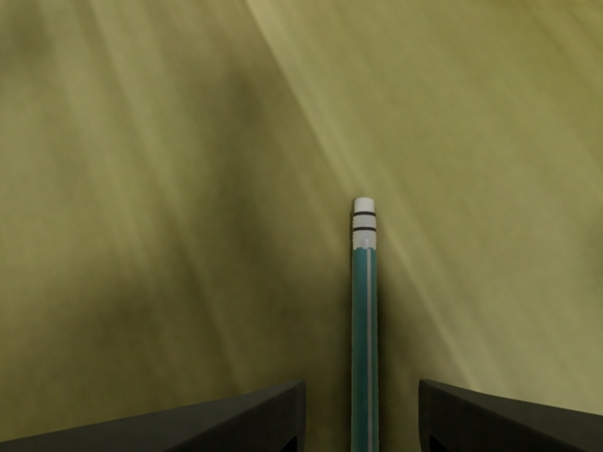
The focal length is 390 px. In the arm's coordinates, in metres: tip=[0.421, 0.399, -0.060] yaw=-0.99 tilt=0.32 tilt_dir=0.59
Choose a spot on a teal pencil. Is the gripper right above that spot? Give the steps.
Teal pencil: at (361, 420)
Where the gripper would land: (361, 397)
Error right in the image: about 0.000 m
Error up in the image: about -0.006 m
Image right, in the arm's axes = (cos(yaw), sin(yaw)) = (cos(-0.99), sin(-0.99)) = (0.549, -0.836)
Image up, in the arm's axes = (-sin(yaw), cos(yaw)) = (0.836, 0.549)
Move = error right * image right + error up * image up = 0.000 * (0.549, -0.836) + (-0.006) * (0.836, 0.549) = (-0.005, -0.003) m
New position = tip + move = (0.421, 0.399) + (-0.005, -0.003) = (0.416, 0.396) m
Length of the move = sqrt((-0.005)^2 + (-0.003)^2) = 0.006 m
Lined up (within 0.02 m)? 0.006 < 0.02, so yes
